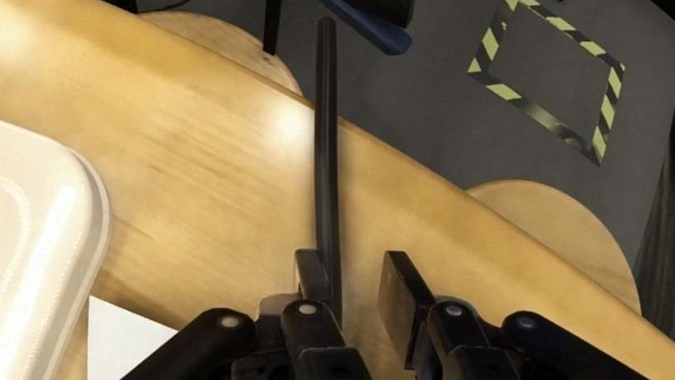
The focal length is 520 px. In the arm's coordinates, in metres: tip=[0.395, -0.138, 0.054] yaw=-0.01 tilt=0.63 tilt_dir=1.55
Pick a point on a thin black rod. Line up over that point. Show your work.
Thin black rod: pixel (328, 225)
Where the gripper would land: (339, 282)
Offset right in the picture ≈ -0.004 m
Offset up in the picture ≈ 0.020 m
Picture right, in the arm's axes = (cos(yaw), sin(yaw)) = (cos(-0.01), sin(-0.01)) = (1.000, -0.010)
Picture up, in the arm's axes = (-sin(yaw), cos(yaw)) = (0.010, 1.000)
Move = offset right × picture right + offset up × picture up = -0.004 × (1.000, -0.010) + 0.020 × (0.010, 1.000) = (-0.004, 0.020) m
Goal = tip + move = (0.395, -0.138) + (-0.004, 0.020) = (0.391, -0.118) m
Length of the move = √((-0.004)² + 0.020²) = 0.02040 m
Lined up before moving (within 0.02 m)? 0.02040 ≥ 0.02, so no
